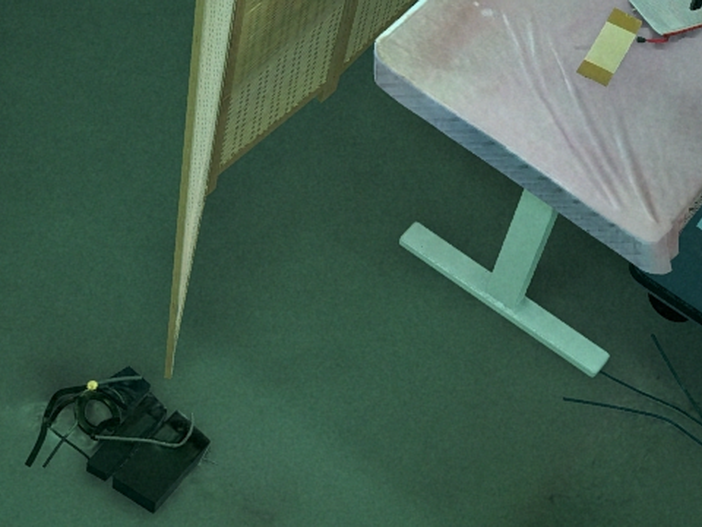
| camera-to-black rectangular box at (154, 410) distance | 4.23 m |
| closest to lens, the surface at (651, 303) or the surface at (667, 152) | the surface at (667, 152) |
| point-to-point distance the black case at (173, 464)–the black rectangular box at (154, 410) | 0.15 m |
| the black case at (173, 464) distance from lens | 4.14 m |
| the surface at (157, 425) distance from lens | 4.24 m |
